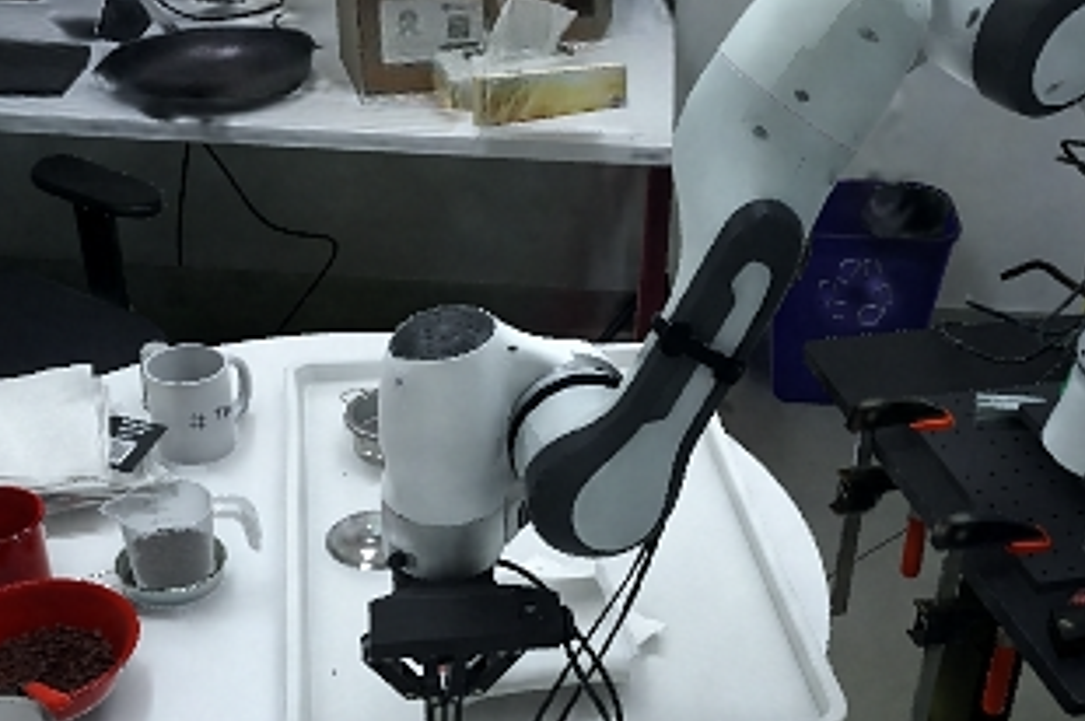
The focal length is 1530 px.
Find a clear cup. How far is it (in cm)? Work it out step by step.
Location: (183, 516)
Edge pixels: (130, 552), (241, 497)
Apparent span = √((241 − 130)² + (552 − 497)²) = 124 px
Real span ≈ 10.6 cm
Distance = focal length × real span ÷ apparent span = 1530 × 10.6 ÷ 124 = 130.8 cm
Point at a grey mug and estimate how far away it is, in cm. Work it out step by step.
Location: (190, 393)
Edge pixels: (197, 343), (197, 465)
Apparent span = 465 − 343 = 122 px
Real span ≈ 12.6 cm
Distance = focal length × real span ÷ apparent span = 1530 × 12.6 ÷ 122 = 158.0 cm
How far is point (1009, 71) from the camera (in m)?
0.934
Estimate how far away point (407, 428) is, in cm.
100.8
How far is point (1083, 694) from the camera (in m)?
1.193
